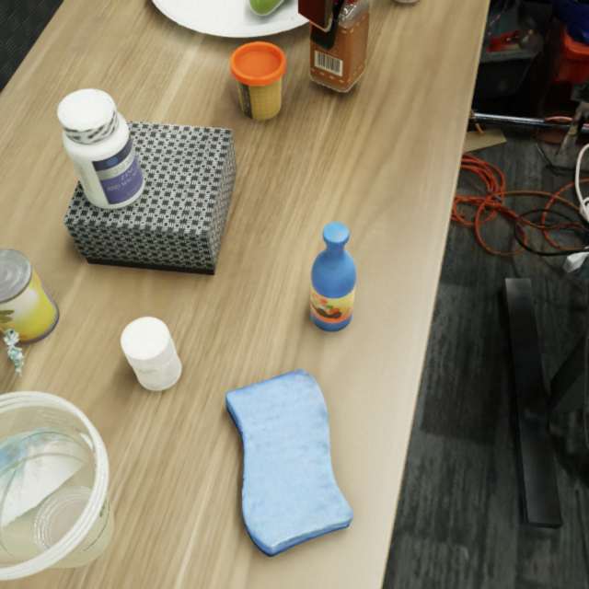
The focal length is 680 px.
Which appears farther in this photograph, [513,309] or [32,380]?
[513,309]

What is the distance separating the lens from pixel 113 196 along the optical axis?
505 millimetres

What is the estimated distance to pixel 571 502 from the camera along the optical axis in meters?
1.50

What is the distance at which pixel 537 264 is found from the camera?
5.992 feet

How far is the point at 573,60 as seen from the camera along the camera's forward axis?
178.2 cm

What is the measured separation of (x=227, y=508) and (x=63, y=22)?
55.0 centimetres

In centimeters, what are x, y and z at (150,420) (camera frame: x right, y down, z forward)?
(-10.5, 9.1, 49.5)

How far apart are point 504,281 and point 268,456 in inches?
55.80

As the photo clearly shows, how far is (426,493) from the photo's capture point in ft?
4.98

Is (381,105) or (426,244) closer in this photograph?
(426,244)

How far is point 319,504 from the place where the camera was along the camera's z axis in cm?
44.0

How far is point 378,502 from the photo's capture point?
0.46 metres

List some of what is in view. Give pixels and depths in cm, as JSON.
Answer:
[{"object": "blue block", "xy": [287, 513], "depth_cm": 43.5}, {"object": "white pill bottle", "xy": [109, 165], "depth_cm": 47.9}, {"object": "patterned box", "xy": [189, 223], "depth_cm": 51.2}, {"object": "blue toy bottle", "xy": [331, 312], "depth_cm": 50.3}]

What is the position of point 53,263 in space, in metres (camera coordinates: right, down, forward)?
(-0.201, -0.026, 0.568)

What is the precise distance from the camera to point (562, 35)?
179.2cm

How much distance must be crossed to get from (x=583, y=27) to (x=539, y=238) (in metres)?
0.56

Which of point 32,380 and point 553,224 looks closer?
point 32,380

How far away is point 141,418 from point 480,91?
190.3 cm
